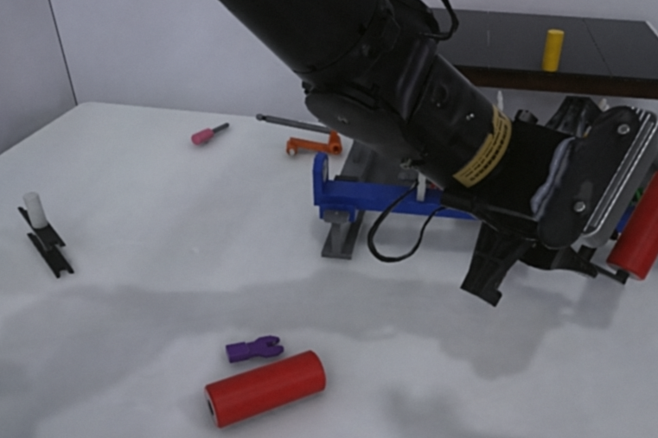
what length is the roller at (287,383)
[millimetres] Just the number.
78

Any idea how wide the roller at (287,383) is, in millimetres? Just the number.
30

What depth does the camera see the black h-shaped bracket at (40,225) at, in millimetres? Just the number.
554

